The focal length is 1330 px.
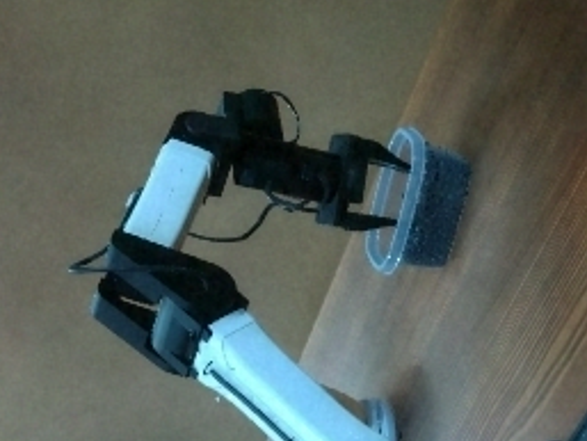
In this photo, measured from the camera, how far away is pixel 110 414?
2.146 meters

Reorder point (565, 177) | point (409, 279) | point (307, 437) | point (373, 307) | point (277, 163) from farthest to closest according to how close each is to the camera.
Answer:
1. point (373, 307)
2. point (409, 279)
3. point (277, 163)
4. point (565, 177)
5. point (307, 437)

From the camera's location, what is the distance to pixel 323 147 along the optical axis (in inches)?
71.66

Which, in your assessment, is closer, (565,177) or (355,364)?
(565,177)

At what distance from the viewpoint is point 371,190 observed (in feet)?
6.102

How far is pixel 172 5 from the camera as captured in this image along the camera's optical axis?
1673mm

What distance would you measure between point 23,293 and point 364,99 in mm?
585

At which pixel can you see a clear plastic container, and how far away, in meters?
(446, 225), 1.478 meters

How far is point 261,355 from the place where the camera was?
1180 millimetres

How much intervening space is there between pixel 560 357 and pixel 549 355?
2.5 cm

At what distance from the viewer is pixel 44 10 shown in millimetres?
1672

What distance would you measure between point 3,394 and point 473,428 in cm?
99.1

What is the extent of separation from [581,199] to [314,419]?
313 mm

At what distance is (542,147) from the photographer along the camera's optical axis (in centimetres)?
129.9

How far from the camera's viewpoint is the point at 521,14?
1.419 meters

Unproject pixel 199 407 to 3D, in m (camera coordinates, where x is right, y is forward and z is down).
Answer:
(-0.149, 2.146, 0.301)

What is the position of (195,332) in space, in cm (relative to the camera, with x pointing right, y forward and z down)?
(-8.6, 118.3, 9.9)

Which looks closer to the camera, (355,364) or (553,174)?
(553,174)
